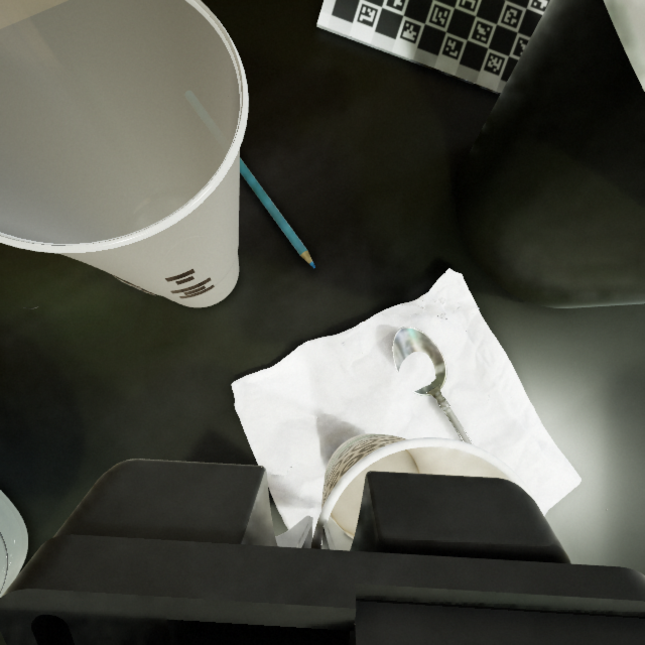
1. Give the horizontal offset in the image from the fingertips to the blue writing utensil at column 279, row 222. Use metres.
Looks like 0.038 m to the left.
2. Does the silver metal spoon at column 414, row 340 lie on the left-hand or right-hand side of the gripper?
Hmm, right.
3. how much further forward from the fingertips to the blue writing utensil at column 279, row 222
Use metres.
Close to 0.188 m.
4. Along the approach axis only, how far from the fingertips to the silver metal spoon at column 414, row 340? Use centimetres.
About 14.5 cm.
